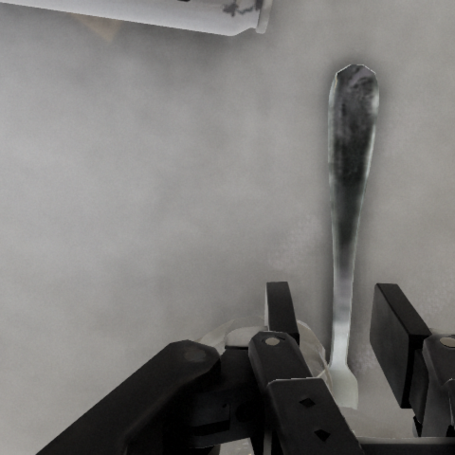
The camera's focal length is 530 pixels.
- For a straight-on approach to the point at x=148, y=75, what lateral and vertical repositioning does the gripper need first? Give it in centimeters. Answer in JSON. Count right and up as positive.
- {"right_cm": -6.2, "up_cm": 7.2}
- to reach the utensil do the jaws go right? Answer in JSON.
- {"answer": true}
- From the jaws, how far left or right is the point at x=374, y=134? Give it in centimeters. Answer in JSON. Use signs: + is right.
- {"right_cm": 2.0}
- What's the planar correction from the current tool axis to the point at x=76, y=187? Give it in centimeters. Answer in JSON. Count right and up as positive.
- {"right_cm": -9.2, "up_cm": 3.1}
- How far is the utensil beyond where the jaws currently end, along the gripper axis? Give it in centimeters. Answer in JSON.
- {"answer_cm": 3.8}
- Robot, how far forward along the gripper's pointing direction is the point at x=148, y=75 from your fingertips? Give it in centimeters. Answer in JSON.
- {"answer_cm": 4.1}
